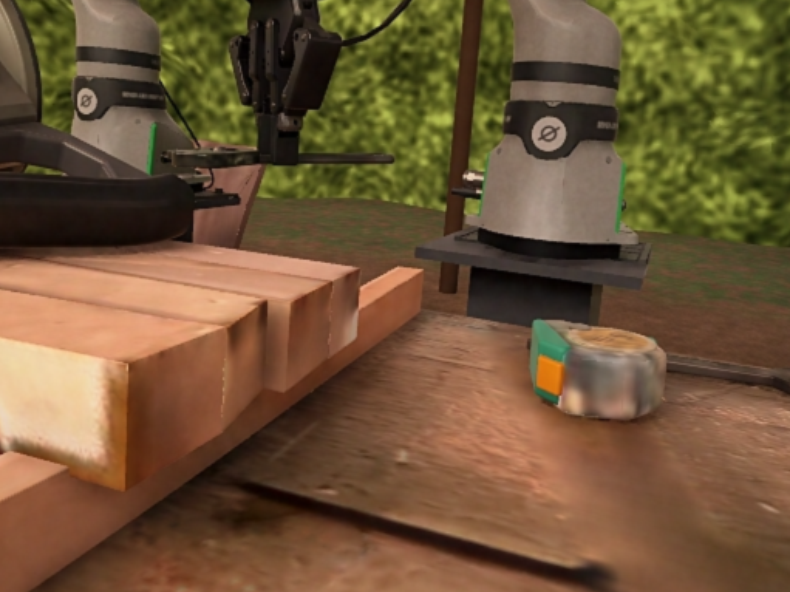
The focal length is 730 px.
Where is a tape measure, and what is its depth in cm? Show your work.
Location: (631, 390)
Edge pixels: (530, 363), (664, 378)
Size in the image = sqrt((664 - 530)^2 + (378 - 363)^2) = 135 px
Actual size ≈ 6.5 cm
Distance from the camera = focal length * actual size / size in the image = 730 * 6.5 / 135 = 35.1 cm
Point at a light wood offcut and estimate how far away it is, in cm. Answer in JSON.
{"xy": [82, 388], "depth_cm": 19.9}
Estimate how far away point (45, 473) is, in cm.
19.9
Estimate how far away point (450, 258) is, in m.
0.77
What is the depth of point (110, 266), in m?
0.32
